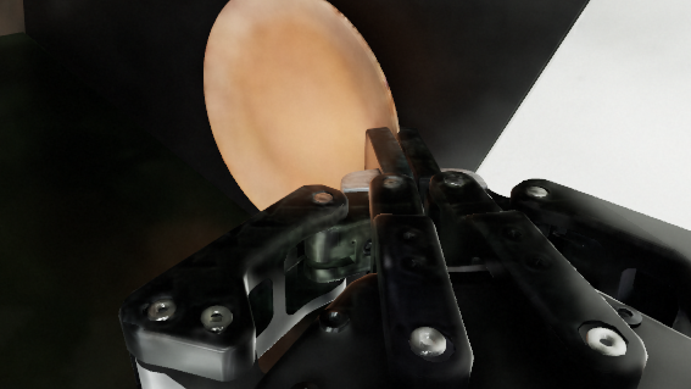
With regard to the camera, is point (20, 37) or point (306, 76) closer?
point (306, 76)

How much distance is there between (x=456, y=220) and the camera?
0.381 ft

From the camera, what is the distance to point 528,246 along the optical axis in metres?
0.100

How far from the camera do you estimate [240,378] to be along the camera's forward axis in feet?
0.281

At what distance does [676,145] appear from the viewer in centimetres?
21.7

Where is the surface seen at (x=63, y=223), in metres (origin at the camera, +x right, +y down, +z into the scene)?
(-0.121, 0.013, 0.210)

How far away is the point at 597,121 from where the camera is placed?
229 millimetres

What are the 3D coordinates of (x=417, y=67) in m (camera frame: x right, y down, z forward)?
(0.024, -0.043, 0.174)

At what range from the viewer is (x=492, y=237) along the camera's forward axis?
0.102 meters

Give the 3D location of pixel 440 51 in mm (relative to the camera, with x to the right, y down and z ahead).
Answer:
(30, -46, 167)

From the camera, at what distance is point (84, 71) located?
11.14 inches

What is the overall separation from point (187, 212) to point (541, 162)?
169mm

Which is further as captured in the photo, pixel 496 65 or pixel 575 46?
pixel 575 46

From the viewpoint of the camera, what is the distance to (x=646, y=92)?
0.704 ft

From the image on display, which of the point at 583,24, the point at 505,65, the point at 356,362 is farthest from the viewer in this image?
the point at 583,24

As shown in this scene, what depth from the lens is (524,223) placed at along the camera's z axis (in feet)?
0.349

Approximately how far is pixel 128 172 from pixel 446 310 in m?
0.205

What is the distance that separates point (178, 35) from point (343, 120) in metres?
0.099

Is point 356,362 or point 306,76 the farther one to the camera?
point 306,76

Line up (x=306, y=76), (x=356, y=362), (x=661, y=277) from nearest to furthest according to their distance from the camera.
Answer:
1. (x=356, y=362)
2. (x=661, y=277)
3. (x=306, y=76)

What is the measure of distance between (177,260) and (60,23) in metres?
0.166

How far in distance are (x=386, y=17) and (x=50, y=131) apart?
0.182 m
